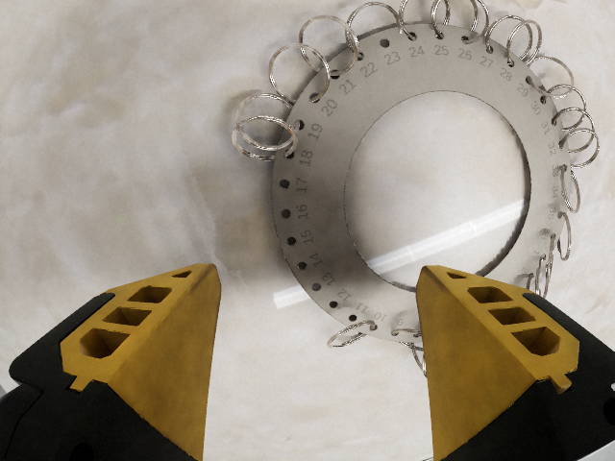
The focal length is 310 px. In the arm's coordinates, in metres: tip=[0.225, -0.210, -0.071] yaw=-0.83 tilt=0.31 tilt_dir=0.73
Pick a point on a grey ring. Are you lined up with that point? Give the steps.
Grey ring: pixel (513, 96)
Where the gripper would land: (317, 253)
Gap right in the image ≈ 0.081 m
Gap up in the image ≈ 0.067 m
Image right, in the arm's axes = (cos(yaw), sin(yaw)) = (cos(-0.83), sin(-0.83)) = (0.675, -0.738)
Image up, in the arm's axes = (-sin(yaw), cos(yaw)) = (0.738, 0.675)
Move = gap right · image right + gap up · image up = 0.081 · (0.675, -0.738) + 0.067 · (0.738, 0.675) = (0.104, -0.015) m
Target = tip + move = (0.225, -0.210) + (0.104, -0.015) = (0.329, -0.225) m
Distance to move = √(0.104² + (-0.015)²) = 0.105 m
Lined up (within 0.02 m)? 0.105 ≥ 0.02, so no
